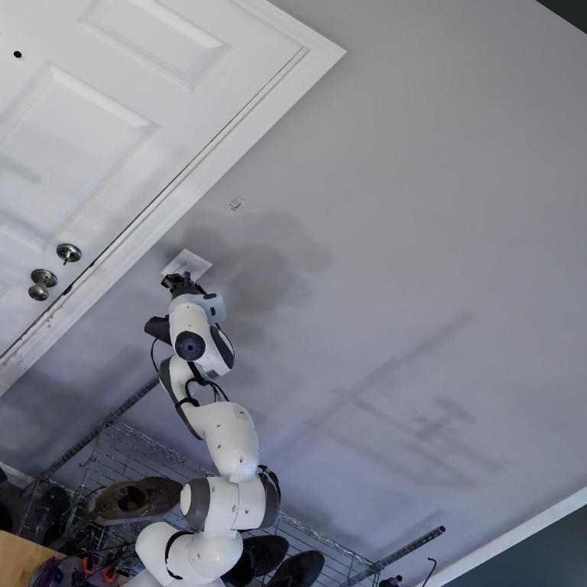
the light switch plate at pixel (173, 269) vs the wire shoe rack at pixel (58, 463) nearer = The light switch plate.
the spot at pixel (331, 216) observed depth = 414 centimetres.
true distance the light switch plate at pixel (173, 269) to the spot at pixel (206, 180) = 36 centimetres.
